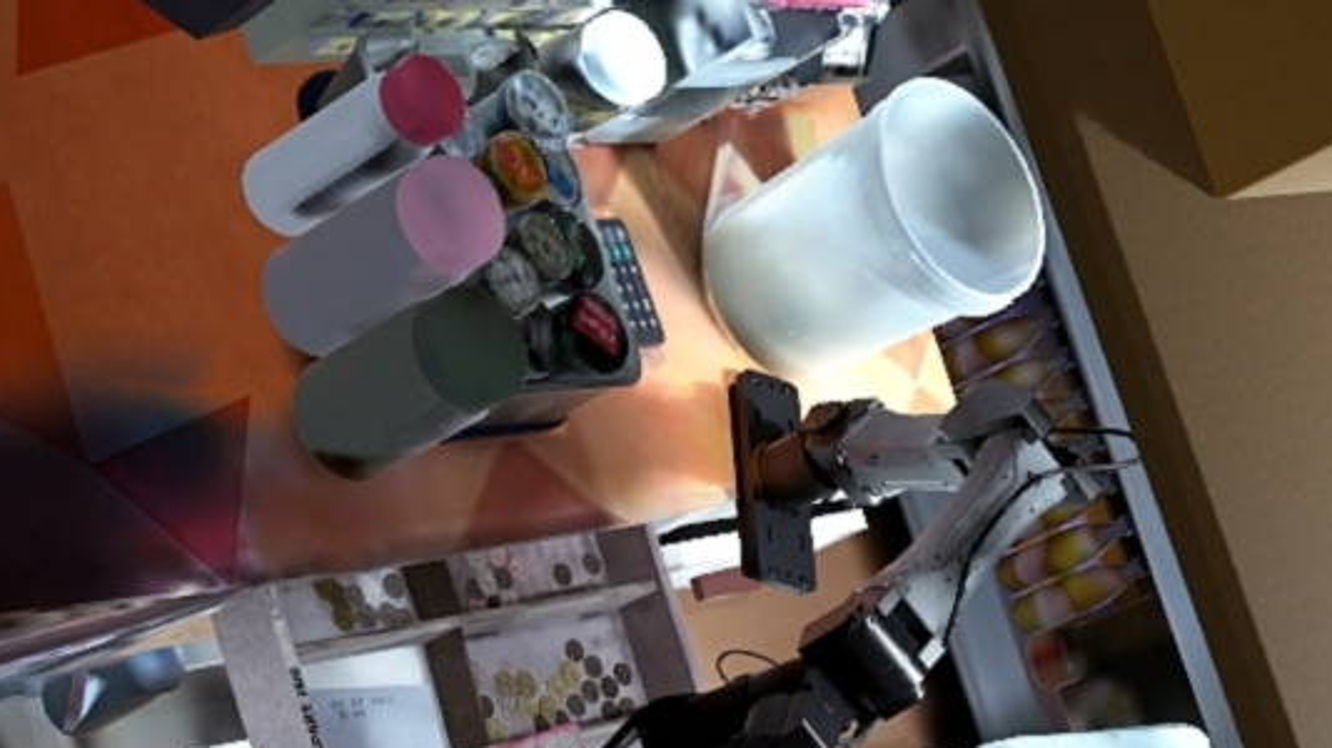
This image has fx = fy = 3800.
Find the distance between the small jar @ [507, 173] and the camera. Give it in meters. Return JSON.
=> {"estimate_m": 3.03}
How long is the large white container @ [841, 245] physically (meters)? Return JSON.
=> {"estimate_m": 0.30}
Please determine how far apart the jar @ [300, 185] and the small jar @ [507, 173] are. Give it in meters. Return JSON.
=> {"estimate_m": 0.18}
